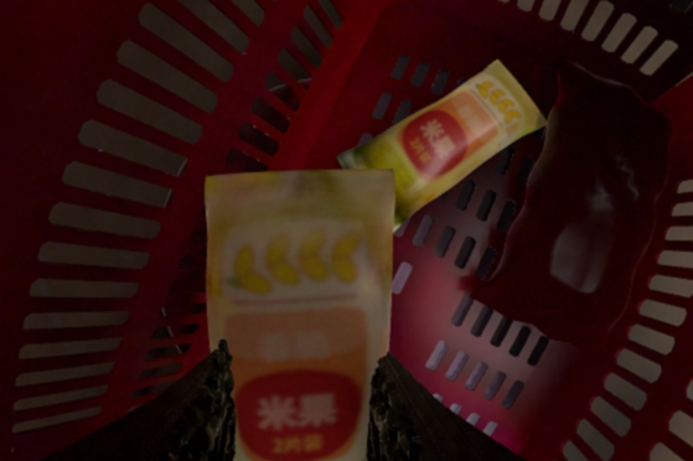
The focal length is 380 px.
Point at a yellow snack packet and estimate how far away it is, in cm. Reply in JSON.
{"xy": [278, 289], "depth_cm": 7.8}
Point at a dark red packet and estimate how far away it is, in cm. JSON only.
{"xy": [564, 258], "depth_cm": 11.7}
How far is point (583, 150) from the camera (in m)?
0.115
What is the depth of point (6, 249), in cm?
8.3
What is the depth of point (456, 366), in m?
0.174
